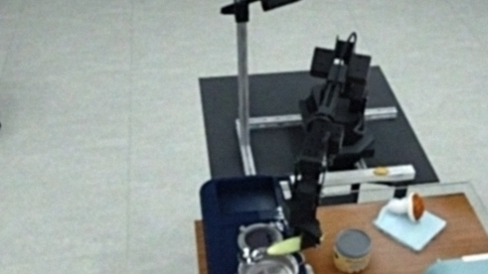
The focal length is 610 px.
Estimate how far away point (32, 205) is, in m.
2.267
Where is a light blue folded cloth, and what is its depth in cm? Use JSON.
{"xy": [406, 230], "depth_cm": 121.8}
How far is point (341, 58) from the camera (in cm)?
103.3
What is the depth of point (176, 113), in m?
2.701
